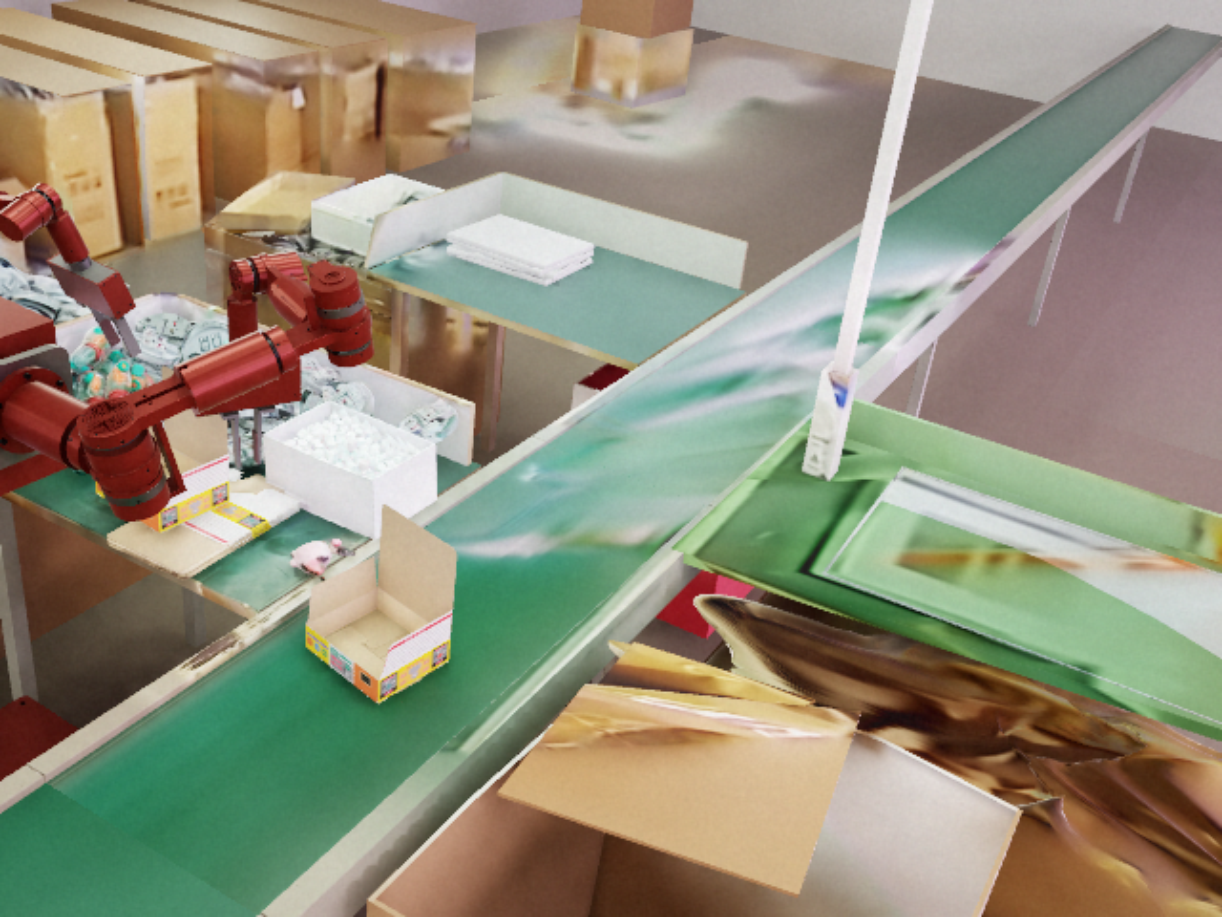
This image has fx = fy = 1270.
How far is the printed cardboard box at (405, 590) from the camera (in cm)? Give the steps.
Physical span ≈ 24.7 cm
Edges: (340, 674), (444, 542)
Span in the image = sqrt((444 - 340)^2 + (674 - 542)^2) = 168 px
Distance from the camera = focal length * physical span / span in the image = 1270 * 24.7 / 168 = 186.7 cm
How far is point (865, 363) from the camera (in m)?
3.103
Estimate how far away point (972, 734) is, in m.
2.217
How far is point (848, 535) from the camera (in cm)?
237.3
